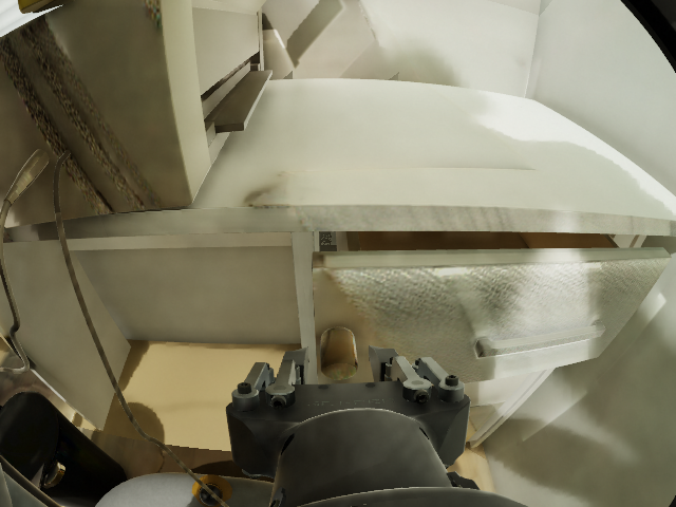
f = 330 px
[INFO] depth of the thin curved rod at (17, 191): 0.103 m
[INFO] pixel (191, 64)–the thin curved rod at (17, 191) distance: 0.116 m
[INFO] viewer distance to pixel (258, 432): 0.097 m
[INFO] farthest of pixel (302, 355) and pixel (280, 439): pixel (302, 355)
[INFO] pixel (43, 49) depth from viewpoint: 0.099 m
[INFO] pixel (302, 355)–pixel (43, 49) distance: 0.226 m
[INFO] foreground pick, pixel (80, 64) vs pixel (55, 266): pixel (80, 64)
[INFO] 3D distance between pixel (55, 266) and pixel (80, 64): 0.750 m
